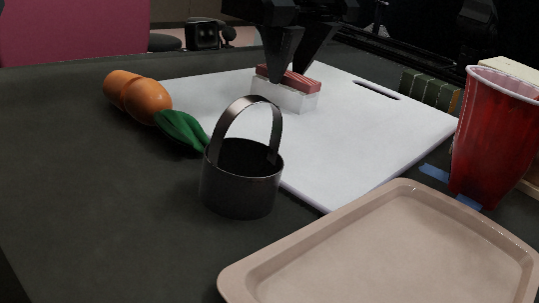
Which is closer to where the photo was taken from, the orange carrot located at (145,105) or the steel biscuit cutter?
the steel biscuit cutter
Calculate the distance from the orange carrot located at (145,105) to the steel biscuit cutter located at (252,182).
0.142 m
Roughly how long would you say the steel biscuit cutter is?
0.082 m
